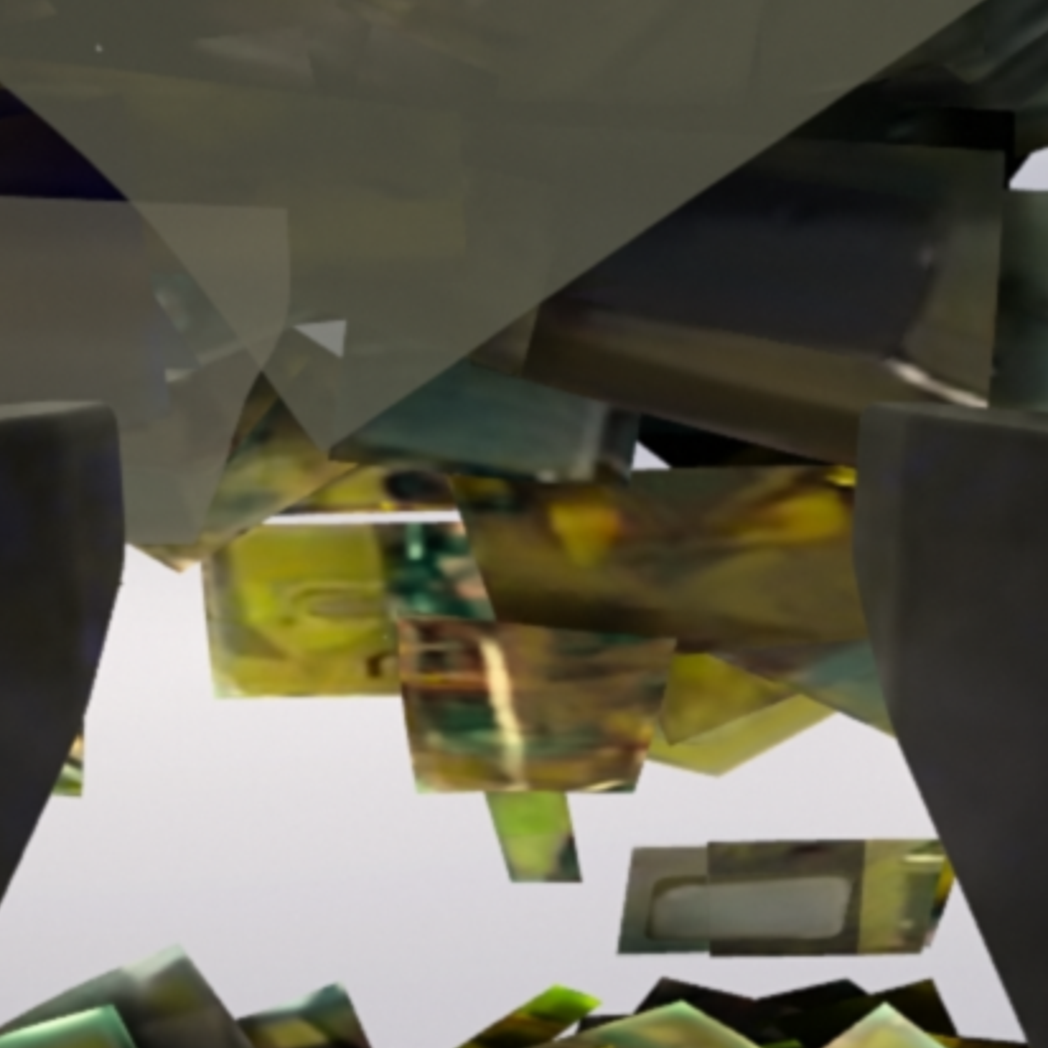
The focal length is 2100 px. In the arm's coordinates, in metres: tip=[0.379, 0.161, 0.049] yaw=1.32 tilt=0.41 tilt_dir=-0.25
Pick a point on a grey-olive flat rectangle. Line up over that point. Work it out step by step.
Grey-olive flat rectangle: pixel (751, 886)
Where the gripper would land: (491, 133)
Error right in the picture ≈ 0.033 m
Error up in the picture ≈ -0.150 m
Picture right, in the arm's axes = (cos(yaw), sin(yaw)) = (cos(1.32), sin(1.32)) = (0.248, 0.969)
Picture up, in the arm's axes = (-sin(yaw), cos(yaw)) = (-0.969, 0.248)
Move = error right × picture right + error up × picture up = 0.033 × (0.248, 0.969) + (-0.150) × (-0.969, 0.248) = (0.154, -0.005) m
Target = tip + move = (0.379, 0.161) + (0.154, -0.005) = (0.533, 0.156) m
Length of the move = √(0.154² + (-0.005)²) = 0.154 m
Lined up to begin with (within 0.02 m)? 0.154 ≥ 0.02, so no
